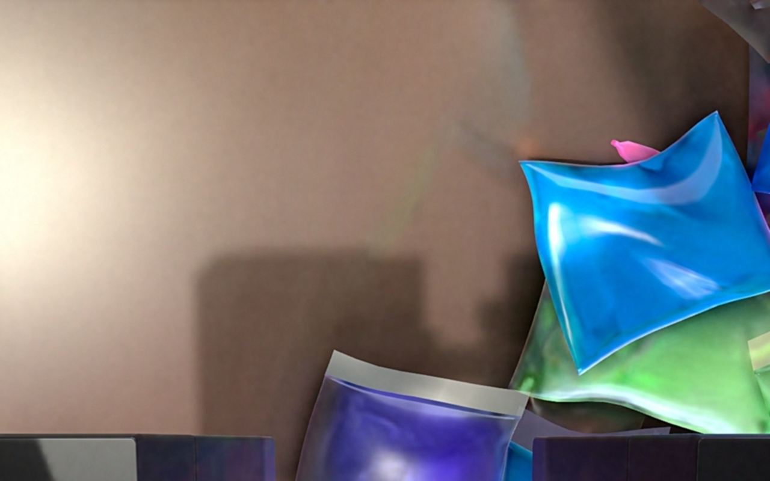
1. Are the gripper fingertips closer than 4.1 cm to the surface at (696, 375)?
No
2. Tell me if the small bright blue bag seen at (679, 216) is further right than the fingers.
Yes
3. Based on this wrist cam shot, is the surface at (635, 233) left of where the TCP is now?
No
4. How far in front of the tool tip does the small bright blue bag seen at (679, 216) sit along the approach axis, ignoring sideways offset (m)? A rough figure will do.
0.03 m from the fingertips.
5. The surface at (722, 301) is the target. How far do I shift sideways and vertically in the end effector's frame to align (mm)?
Shift 84 mm to the right and 26 mm up.
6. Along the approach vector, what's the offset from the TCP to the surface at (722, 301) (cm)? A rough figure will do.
Looks like 4 cm.
